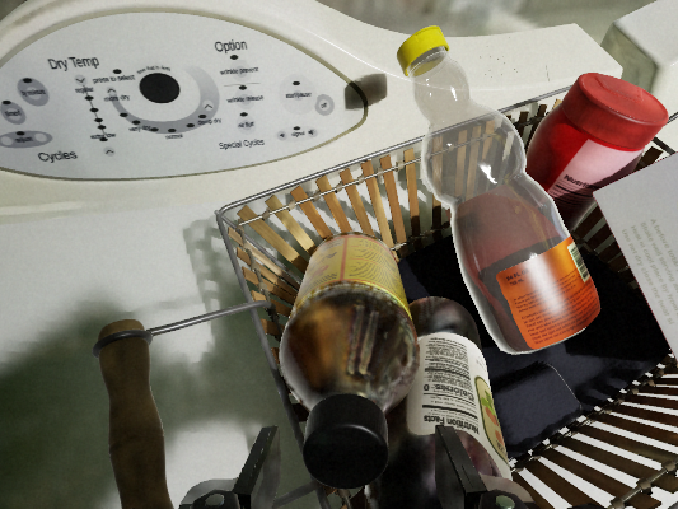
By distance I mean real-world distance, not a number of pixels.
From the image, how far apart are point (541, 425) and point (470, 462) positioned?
162 mm

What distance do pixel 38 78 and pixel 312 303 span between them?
1.051 feet

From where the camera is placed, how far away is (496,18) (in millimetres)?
650

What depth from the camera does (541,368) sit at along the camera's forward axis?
26.8cm

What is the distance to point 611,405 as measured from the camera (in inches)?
10.33

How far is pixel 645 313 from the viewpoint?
280 millimetres

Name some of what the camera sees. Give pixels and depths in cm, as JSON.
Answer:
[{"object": "clear bottle", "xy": [487, 186], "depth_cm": 25.3}, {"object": "brown wicker basket", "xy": [130, 453], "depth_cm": 15.1}]

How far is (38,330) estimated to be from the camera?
0.328 metres

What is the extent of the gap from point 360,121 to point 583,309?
0.247m

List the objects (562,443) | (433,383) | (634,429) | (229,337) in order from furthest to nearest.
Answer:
(229,337) > (562,443) > (634,429) > (433,383)

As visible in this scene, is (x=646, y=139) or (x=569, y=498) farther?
(x=646, y=139)

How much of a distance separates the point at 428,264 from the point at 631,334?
15.5 cm

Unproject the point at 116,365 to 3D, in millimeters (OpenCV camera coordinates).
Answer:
(-94, 47, 168)

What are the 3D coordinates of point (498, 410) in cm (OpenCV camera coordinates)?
(10.4, 10.2, 25.0)

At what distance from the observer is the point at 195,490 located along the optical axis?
11.1 cm

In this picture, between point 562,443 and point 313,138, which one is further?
point 313,138

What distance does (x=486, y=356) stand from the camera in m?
0.286

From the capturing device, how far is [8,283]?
0.354 m
